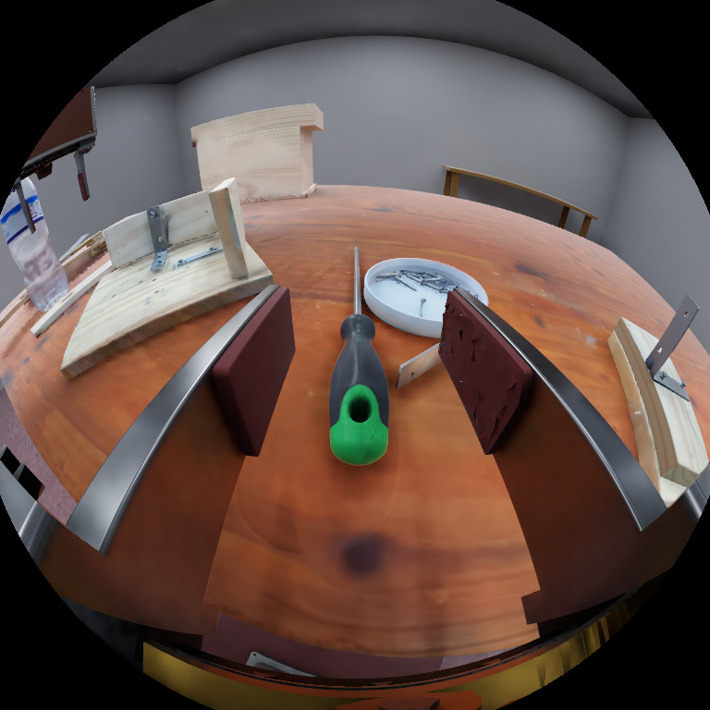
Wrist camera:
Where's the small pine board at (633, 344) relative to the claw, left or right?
right
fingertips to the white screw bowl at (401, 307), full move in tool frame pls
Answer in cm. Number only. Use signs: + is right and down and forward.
+3.0, +3.5, +10.5
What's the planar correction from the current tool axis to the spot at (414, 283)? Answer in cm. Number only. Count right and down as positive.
+4.7, +2.7
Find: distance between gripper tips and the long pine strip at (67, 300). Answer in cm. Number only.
43.8
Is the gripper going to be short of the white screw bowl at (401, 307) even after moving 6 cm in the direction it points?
Yes
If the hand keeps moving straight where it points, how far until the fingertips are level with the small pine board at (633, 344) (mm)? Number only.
41
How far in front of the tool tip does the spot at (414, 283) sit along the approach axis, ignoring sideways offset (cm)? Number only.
14.2
